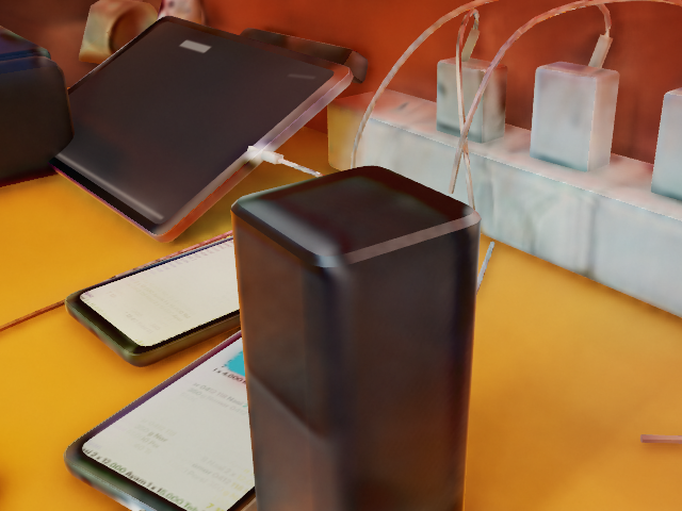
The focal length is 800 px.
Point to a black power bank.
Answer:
(331,315)

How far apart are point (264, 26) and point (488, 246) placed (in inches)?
14.16

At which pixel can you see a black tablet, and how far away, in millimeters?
(148, 166), 559 millimeters

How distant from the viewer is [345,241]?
200 mm

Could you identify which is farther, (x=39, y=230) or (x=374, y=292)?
(x=39, y=230)

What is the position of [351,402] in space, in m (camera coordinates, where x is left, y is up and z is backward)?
(-0.003, -0.039, -0.210)

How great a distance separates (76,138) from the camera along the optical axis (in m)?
0.63

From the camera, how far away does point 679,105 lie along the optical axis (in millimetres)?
400

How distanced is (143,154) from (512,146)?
0.844 ft

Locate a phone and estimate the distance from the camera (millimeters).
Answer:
[152,313], 411 millimeters

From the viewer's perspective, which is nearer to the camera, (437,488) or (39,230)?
(437,488)

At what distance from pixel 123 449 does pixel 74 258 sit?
8.41 inches

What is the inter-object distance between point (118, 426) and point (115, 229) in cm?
23.4

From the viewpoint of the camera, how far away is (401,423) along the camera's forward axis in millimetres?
224

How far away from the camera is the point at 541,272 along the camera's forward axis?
46.6cm

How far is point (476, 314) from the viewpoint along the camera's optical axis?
424mm

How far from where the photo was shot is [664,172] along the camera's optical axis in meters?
0.42

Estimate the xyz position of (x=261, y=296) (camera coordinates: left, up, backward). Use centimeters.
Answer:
(2.2, -1.1, -22.1)

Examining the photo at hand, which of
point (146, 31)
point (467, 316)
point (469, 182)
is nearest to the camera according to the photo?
point (467, 316)

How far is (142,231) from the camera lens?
0.53 meters
